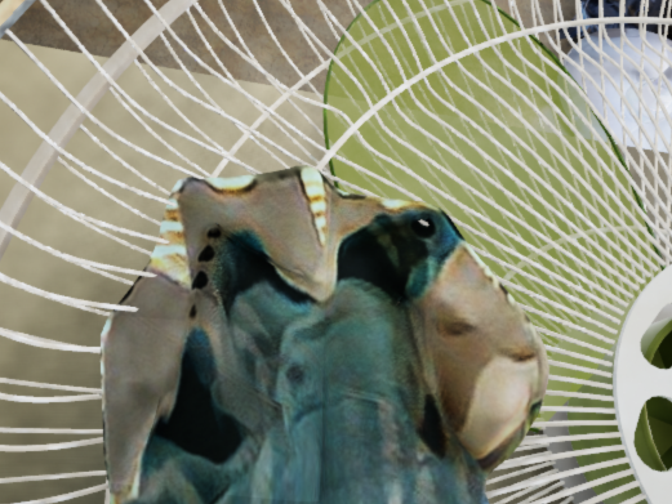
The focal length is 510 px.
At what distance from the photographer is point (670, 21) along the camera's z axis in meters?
0.186

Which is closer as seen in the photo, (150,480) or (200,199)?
(150,480)

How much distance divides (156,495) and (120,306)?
4.6cm

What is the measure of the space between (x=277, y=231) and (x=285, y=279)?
0.044ft

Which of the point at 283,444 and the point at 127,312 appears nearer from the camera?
the point at 283,444

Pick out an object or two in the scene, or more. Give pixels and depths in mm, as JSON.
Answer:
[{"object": "teal checked rag", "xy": [239, 428], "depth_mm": 111}]

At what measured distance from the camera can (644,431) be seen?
0.130 meters

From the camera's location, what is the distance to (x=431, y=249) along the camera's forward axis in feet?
0.448

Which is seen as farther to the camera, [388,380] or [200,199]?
[200,199]

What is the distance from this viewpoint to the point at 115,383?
12.0 cm

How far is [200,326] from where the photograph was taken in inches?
5.21

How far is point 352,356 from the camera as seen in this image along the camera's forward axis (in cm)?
11.8

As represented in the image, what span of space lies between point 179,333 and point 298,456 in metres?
0.044

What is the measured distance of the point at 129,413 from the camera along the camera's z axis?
11.5cm

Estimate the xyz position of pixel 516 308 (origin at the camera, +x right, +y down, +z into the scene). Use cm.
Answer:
(4.4, 1.4, 12.4)

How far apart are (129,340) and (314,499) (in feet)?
0.193

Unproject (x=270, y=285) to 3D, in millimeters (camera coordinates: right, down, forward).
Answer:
(-17, 9, 133)

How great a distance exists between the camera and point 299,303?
13.1cm
